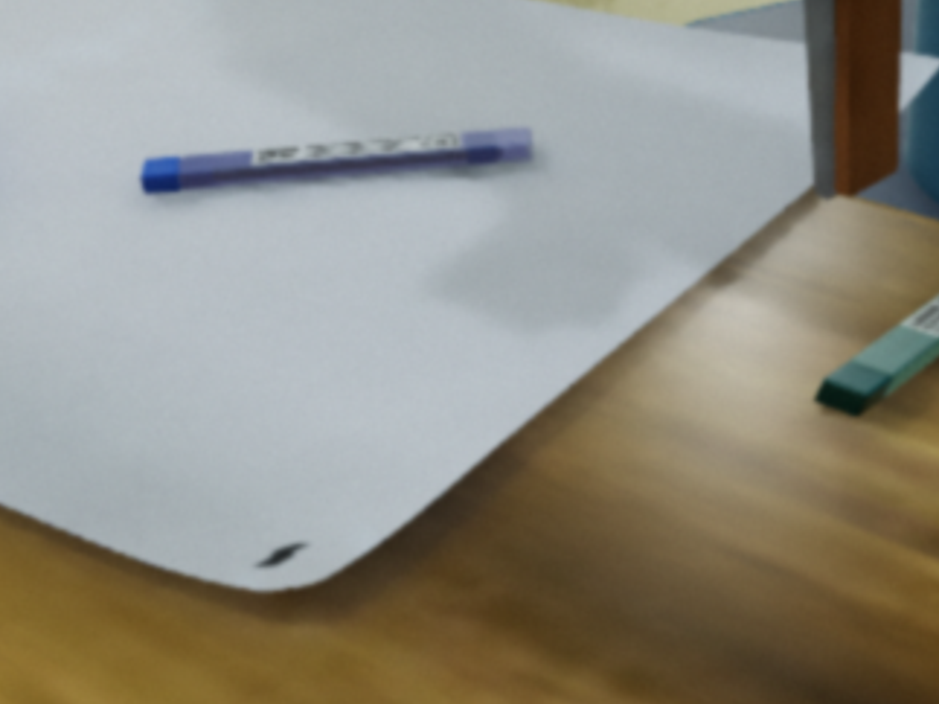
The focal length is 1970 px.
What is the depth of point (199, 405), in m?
0.31
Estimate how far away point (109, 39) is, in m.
0.46
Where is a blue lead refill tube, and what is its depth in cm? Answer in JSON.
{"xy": [469, 149], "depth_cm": 38.7}
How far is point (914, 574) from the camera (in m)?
0.27
